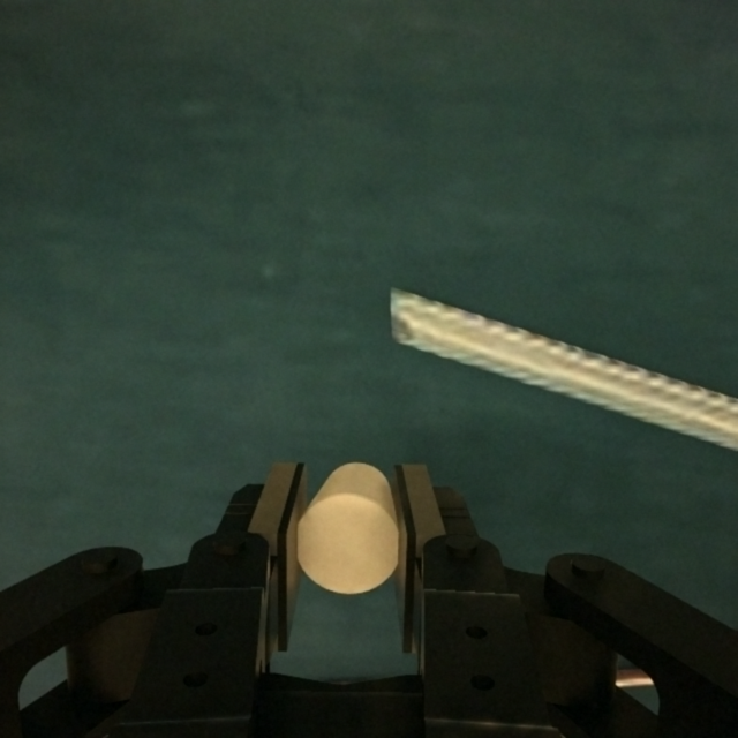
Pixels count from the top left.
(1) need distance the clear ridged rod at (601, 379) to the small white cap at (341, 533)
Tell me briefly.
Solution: Just about 9.5 cm.
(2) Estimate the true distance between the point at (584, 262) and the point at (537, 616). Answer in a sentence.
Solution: That's roughly 13.1 cm.
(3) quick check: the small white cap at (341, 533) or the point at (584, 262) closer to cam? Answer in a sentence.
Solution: The small white cap at (341, 533) is closer to the camera.
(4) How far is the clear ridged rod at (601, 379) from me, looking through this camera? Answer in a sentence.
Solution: I'd say 20.1 cm.
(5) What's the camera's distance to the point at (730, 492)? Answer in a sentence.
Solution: That's 21.9 cm.
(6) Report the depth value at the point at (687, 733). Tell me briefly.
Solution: Roughly 8.8 cm.
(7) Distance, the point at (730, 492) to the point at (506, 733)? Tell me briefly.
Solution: Close to 18.2 cm.
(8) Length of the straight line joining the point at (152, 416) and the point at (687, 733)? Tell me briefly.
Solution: Estimated: 16.3 cm.
